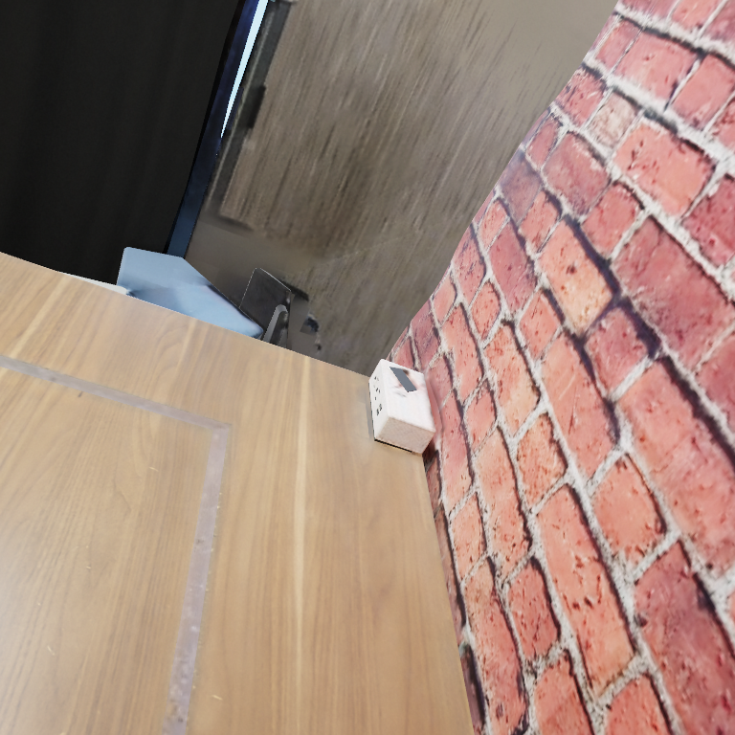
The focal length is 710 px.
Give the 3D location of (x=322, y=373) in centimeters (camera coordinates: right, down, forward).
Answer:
(-6.4, 0.9, 102.9)

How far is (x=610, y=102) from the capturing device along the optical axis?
2.780ft

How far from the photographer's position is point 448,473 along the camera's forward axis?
90.7 cm

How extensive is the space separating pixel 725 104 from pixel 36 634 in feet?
2.377

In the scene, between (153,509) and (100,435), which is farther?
(100,435)

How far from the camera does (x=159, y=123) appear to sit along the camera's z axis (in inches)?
77.07

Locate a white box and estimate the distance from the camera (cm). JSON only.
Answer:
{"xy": [401, 396], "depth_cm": 97.4}

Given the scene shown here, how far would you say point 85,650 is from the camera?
559mm

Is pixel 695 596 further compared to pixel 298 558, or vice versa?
pixel 298 558

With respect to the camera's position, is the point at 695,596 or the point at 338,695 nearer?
the point at 695,596

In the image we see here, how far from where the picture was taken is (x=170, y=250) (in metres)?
2.201

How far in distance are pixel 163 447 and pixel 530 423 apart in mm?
395

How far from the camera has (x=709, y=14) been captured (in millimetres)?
720

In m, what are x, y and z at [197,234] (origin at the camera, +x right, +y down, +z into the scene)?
(-0.524, -0.409, 2.201)

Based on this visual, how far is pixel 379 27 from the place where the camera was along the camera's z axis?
1911mm

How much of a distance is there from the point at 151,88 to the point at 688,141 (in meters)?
1.608

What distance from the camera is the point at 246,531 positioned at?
0.727 meters

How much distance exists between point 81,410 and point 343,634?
364 millimetres
